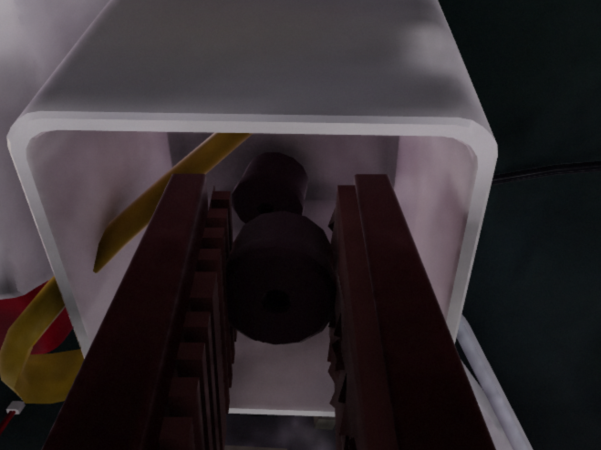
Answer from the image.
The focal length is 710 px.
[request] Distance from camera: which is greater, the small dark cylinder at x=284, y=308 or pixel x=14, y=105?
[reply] pixel x=14, y=105
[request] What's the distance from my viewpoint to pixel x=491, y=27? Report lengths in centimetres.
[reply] 28.4
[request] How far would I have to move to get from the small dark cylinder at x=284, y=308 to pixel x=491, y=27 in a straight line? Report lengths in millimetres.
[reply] 239
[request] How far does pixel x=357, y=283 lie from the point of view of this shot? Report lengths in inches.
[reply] 2.5
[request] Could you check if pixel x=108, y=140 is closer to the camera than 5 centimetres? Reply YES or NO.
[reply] NO
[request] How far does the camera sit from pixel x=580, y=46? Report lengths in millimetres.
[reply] 288
